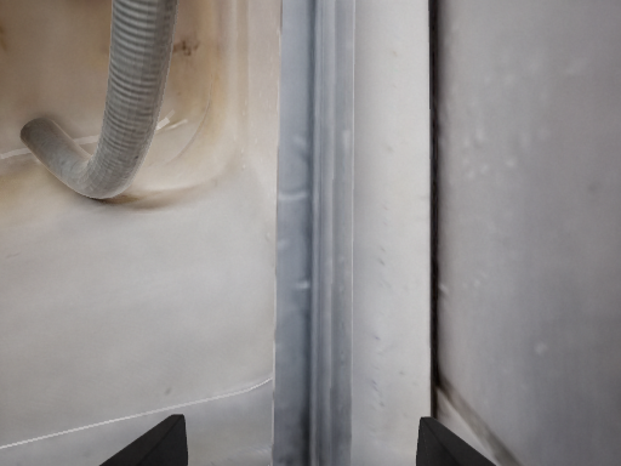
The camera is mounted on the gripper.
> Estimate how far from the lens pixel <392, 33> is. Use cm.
12.9
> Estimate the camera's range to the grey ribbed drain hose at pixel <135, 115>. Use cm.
22.1
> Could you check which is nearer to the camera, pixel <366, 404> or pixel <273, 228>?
pixel <366, 404>
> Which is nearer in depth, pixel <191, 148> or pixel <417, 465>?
pixel <417, 465>
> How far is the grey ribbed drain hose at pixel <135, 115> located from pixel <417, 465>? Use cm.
18.7
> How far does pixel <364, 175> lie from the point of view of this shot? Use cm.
13.9
